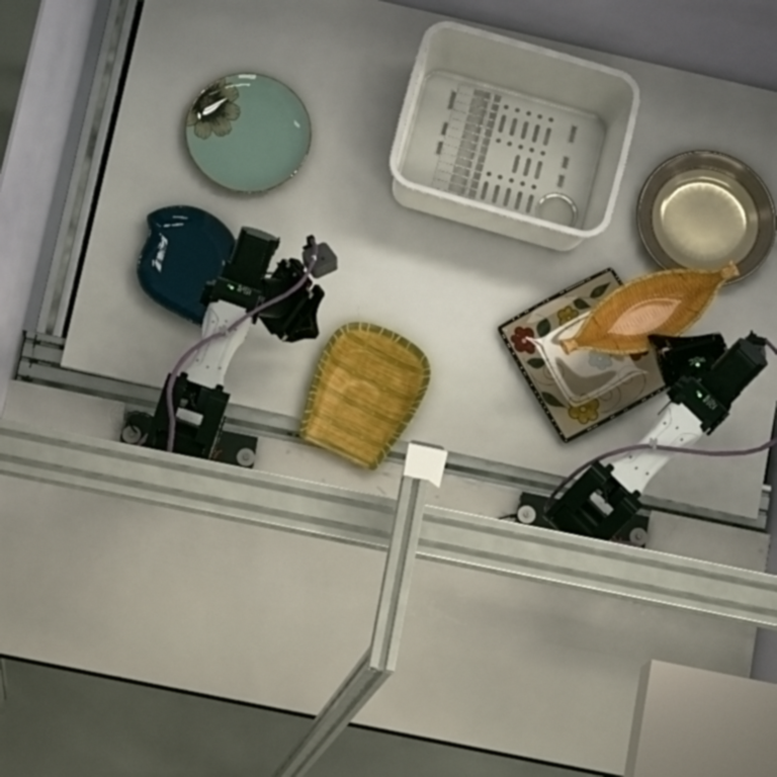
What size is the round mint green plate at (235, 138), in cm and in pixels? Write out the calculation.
True size ≈ 19.7 cm
Edge pixels: (204, 89), (292, 177)
Apparent size = √((292 − 204)² + (177 − 89)²) = 124 px
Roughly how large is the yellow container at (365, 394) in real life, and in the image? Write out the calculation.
True size ≈ 20.9 cm
Edge pixels: (336, 453), (392, 331)
Apparent size = √((392 − 336)² + (453 − 331)²) = 134 px
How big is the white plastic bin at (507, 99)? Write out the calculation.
True size ≈ 35.1 cm
Edge pixels: (402, 106), (624, 169)
Apparent size = √((624 − 402)² + (169 − 106)²) = 231 px
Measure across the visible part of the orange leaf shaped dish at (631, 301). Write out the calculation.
True size ≈ 29.5 cm
Edge pixels: (565, 353), (736, 267)
Apparent size = √((736 − 565)² + (353 − 267)²) = 191 px
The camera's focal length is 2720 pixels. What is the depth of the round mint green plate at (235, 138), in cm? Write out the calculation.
Depth = focal length × true size ÷ apparent size = 2720 × 19.7 ÷ 124 = 432.1 cm
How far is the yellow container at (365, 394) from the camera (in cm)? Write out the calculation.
Depth = focal length × true size ÷ apparent size = 2720 × 20.9 ÷ 134 = 424.2 cm
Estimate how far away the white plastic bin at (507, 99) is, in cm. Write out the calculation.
Depth = focal length × true size ÷ apparent size = 2720 × 35.1 ÷ 231 = 413.3 cm
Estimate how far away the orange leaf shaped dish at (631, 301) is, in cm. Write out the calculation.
Depth = focal length × true size ÷ apparent size = 2720 × 29.5 ÷ 191 = 420.1 cm
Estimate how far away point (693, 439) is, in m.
3.845
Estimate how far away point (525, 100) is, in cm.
432.2
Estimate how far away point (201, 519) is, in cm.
411.5
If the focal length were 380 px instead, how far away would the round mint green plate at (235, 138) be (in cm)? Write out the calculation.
Depth = focal length × true size ÷ apparent size = 380 × 19.7 ÷ 124 = 60.4 cm
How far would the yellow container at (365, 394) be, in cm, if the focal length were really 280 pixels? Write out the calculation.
Depth = focal length × true size ÷ apparent size = 280 × 20.9 ÷ 134 = 43.7 cm
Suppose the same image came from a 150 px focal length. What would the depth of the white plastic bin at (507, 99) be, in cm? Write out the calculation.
Depth = focal length × true size ÷ apparent size = 150 × 35.1 ÷ 231 = 22.8 cm
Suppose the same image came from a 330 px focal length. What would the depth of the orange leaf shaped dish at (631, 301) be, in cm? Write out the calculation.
Depth = focal length × true size ÷ apparent size = 330 × 29.5 ÷ 191 = 51.0 cm
